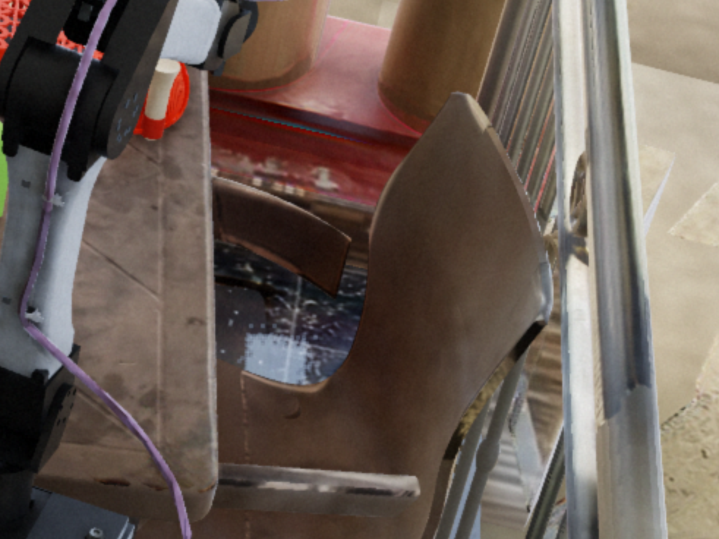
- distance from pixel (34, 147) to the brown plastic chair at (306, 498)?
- 0.59 meters.
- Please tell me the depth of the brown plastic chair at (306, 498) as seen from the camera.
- 2.11 meters.
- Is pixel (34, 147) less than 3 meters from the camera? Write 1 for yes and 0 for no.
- 1
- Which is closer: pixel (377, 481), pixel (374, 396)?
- Pixel (377, 481).
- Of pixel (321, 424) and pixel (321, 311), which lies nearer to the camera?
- Pixel (321, 424).
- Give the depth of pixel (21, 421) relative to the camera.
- 1.75 meters.
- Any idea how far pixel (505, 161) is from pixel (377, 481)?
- 0.36 meters.
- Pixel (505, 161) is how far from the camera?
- 2.28 meters.
